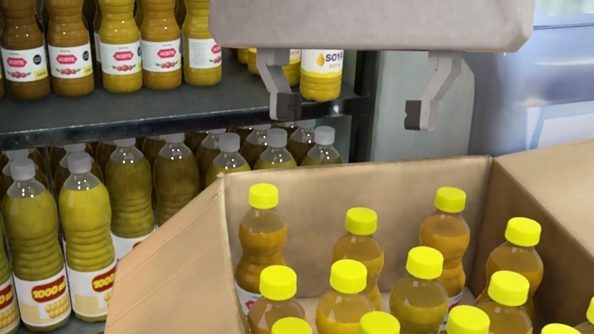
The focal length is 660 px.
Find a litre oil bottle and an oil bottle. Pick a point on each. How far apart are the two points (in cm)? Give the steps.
Litre oil bottle: at (37, 300), depth ≈ 103.2 cm
Oil bottle: at (64, 18), depth ≈ 96.8 cm
Difference across the image ≈ 43.0 cm
Depth difference = 103.2 - 96.8 = 6.4 cm
Total distance = sqrt(difference across the image^2 + depth difference^2) = sqrt(43.0^2 + 6.4^2) = 43.5 cm
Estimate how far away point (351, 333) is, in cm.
57.9
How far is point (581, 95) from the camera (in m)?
0.814
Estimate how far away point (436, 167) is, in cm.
81.1
